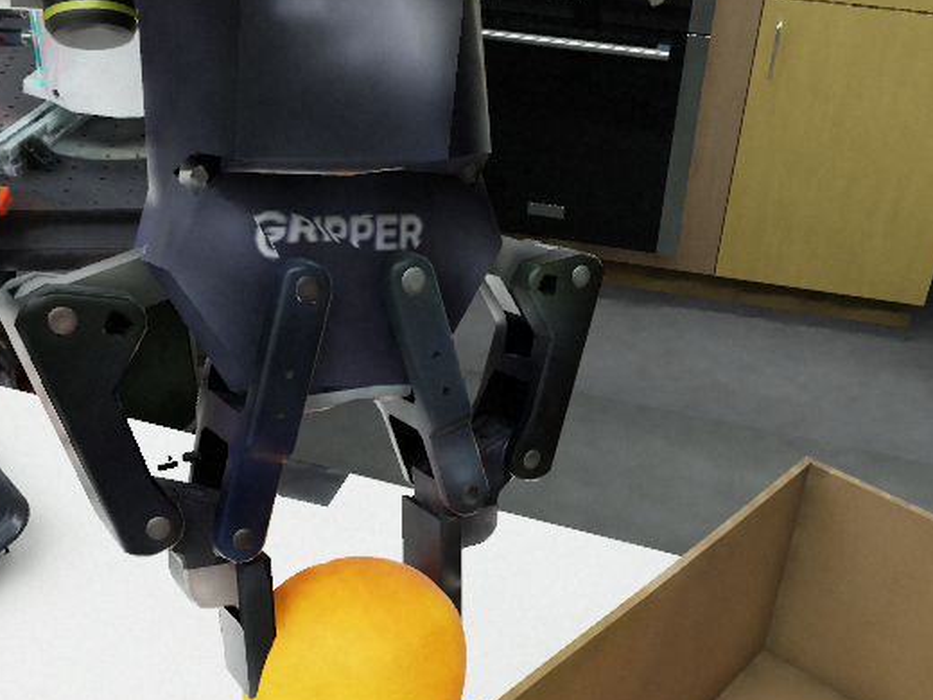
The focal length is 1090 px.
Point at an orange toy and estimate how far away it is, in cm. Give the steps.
Location: (365, 697)
Opposite edges: (274, 643), (461, 699)
Span in pixels = √((461 − 274)² + (699 − 643)²) = 195 px
Real span ≈ 4.6 cm
Distance = focal length × real span ÷ span in pixels = 1090 × 4.6 ÷ 195 = 25.7 cm
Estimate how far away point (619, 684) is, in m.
0.406
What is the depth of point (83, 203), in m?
0.887
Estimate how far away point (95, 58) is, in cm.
90.1
